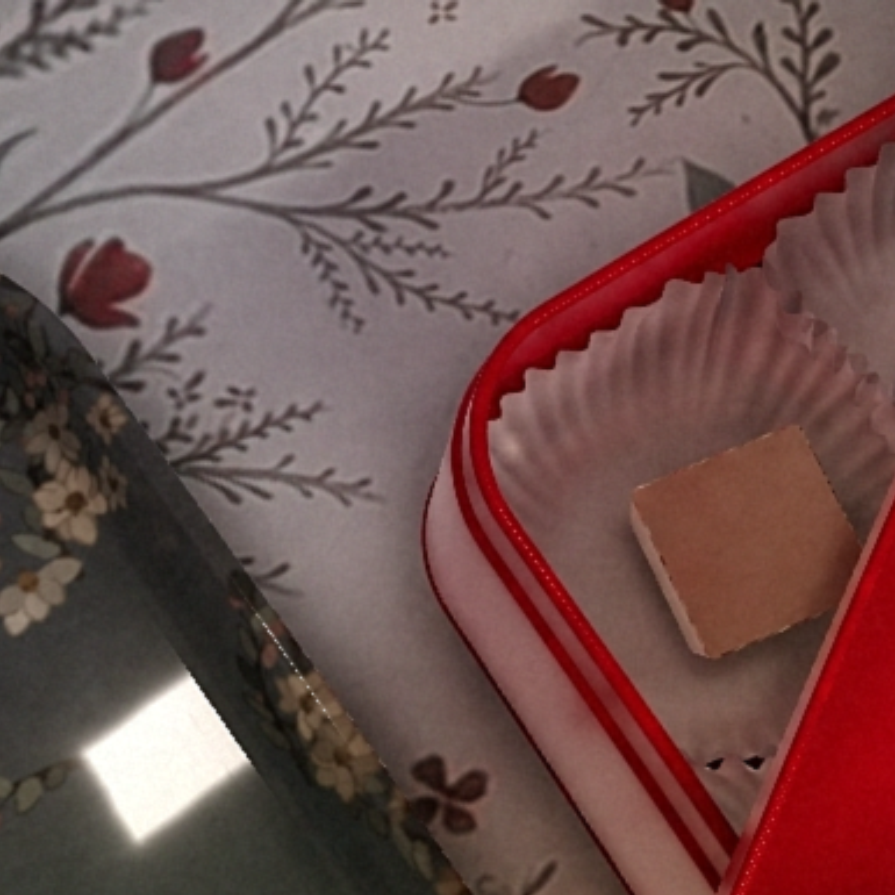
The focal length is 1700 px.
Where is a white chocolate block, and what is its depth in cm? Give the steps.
Position in the image: (745, 505)
Edges: (658, 581), (839, 504)
Size in the image = √((839 - 658)² + (581 - 504)²) = 197 px
Physical size ≈ 2.8 cm
Distance from the camera = focal length × physical size / size in the image = 1700 × 2.8 / 197 = 24.2 cm
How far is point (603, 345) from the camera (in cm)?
24.2
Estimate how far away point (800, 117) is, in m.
0.280
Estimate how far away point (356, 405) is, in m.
0.269
